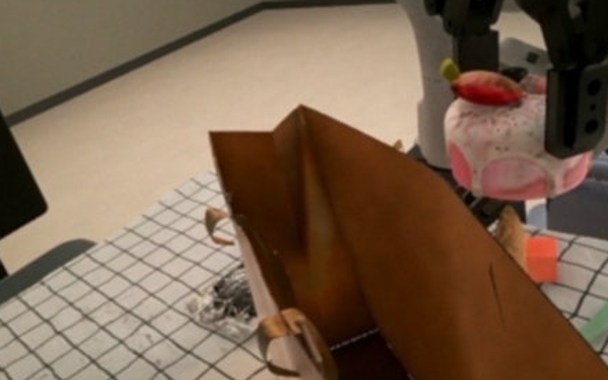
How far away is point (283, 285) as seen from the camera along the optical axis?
14.87 inches

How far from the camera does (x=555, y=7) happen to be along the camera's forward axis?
0.696 feet

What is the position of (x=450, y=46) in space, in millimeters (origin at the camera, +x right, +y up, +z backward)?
(210, 206, -852)

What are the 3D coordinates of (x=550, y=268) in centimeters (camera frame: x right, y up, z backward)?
(27.5, -8.8, -65.8)

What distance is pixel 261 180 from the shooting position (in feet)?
1.709

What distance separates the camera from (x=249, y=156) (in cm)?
51.0

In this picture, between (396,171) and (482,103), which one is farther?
(396,171)

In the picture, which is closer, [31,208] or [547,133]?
[547,133]

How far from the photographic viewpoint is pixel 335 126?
486 mm

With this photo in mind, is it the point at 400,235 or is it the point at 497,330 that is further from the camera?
the point at 400,235

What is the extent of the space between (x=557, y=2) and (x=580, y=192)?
28.15 inches

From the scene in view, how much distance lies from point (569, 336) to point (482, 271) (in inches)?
3.47

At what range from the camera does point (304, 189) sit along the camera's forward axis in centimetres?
54.2

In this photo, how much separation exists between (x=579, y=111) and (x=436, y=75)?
68.4cm

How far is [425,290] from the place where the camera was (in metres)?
0.450

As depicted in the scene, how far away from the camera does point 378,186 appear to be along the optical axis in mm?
460

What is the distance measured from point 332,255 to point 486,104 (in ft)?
1.155

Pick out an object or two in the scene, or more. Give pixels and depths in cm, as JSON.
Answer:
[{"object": "green brush", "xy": [587, 332], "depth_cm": 58.5}, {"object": "brown paper bag", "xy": [460, 293], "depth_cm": 38.3}]
